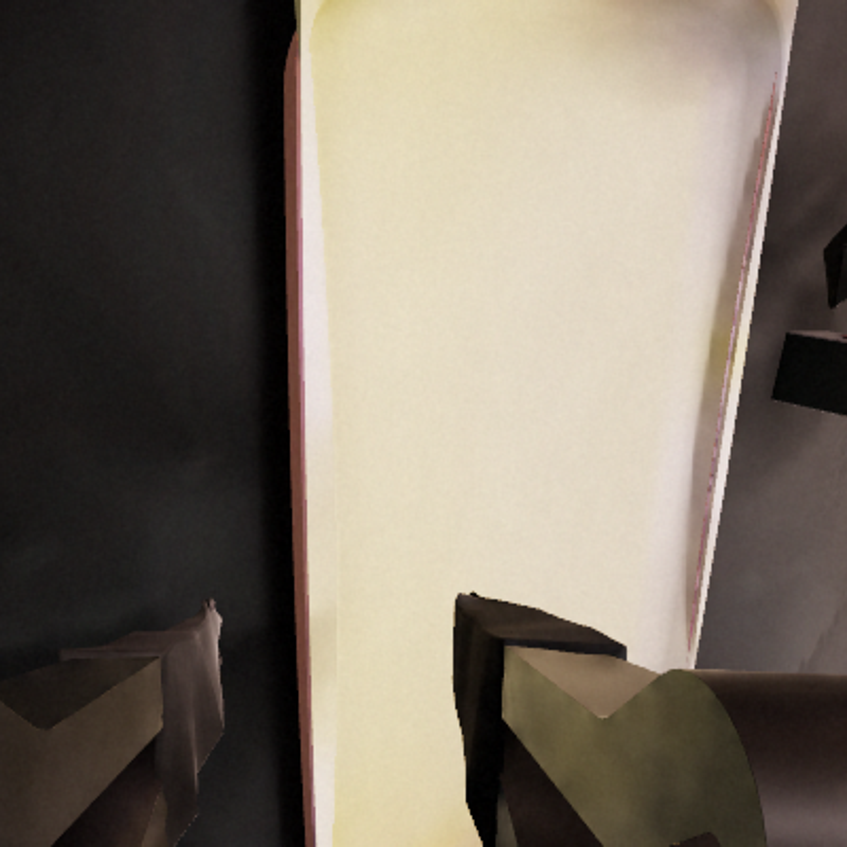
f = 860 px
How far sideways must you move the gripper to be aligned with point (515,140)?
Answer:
32 mm right.
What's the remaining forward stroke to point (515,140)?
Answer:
44 mm.
